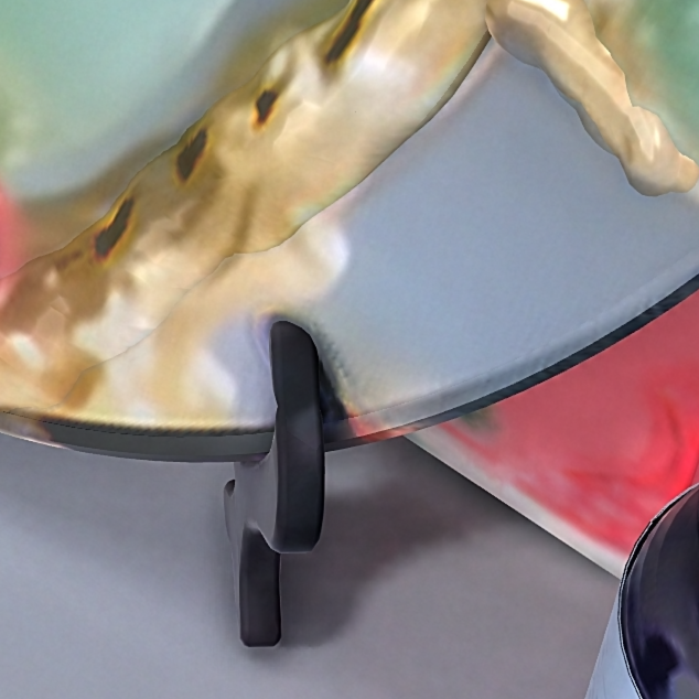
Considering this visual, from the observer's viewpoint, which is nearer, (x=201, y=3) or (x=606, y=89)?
(x=606, y=89)

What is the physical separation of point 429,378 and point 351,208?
23 mm

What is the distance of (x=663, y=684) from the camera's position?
0.767 feet

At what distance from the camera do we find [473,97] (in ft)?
0.855

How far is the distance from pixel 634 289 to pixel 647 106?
2.2 centimetres

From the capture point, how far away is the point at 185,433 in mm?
296

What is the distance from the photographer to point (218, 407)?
292 mm

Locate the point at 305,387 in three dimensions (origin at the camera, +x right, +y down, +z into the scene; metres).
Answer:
(-0.005, 0.005, 0.279)

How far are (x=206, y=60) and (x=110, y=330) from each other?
40mm

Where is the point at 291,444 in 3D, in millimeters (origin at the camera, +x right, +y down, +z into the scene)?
(-7, 12, 275)

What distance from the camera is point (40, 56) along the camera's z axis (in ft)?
0.953

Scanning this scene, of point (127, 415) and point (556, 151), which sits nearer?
point (556, 151)

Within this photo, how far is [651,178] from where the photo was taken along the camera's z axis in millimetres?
250

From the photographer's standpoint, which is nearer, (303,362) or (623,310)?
(623,310)

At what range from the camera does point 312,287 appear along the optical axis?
0.916ft

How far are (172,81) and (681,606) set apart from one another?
9.6 cm

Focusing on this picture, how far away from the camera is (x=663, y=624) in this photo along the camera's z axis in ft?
0.773
